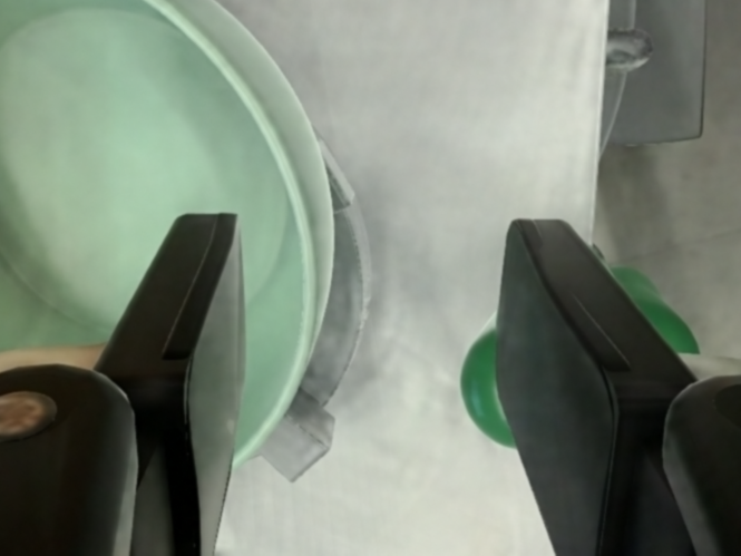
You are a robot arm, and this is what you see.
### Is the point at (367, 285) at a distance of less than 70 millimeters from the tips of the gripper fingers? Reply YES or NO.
NO

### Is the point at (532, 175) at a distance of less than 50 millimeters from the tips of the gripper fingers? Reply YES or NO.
NO

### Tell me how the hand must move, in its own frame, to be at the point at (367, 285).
right by 4 millimeters, down by 55 millimeters and forward by 119 millimeters

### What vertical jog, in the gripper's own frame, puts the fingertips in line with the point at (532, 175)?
down by 23 millimeters

